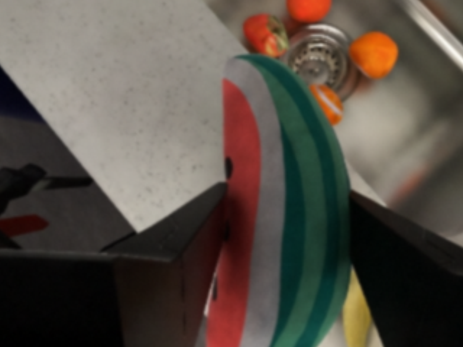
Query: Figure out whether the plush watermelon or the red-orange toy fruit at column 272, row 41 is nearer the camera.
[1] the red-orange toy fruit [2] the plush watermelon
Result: 2
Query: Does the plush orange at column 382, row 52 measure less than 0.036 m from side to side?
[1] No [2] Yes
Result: 1
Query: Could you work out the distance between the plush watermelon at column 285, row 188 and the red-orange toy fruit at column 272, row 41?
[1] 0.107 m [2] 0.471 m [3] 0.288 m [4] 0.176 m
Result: 3
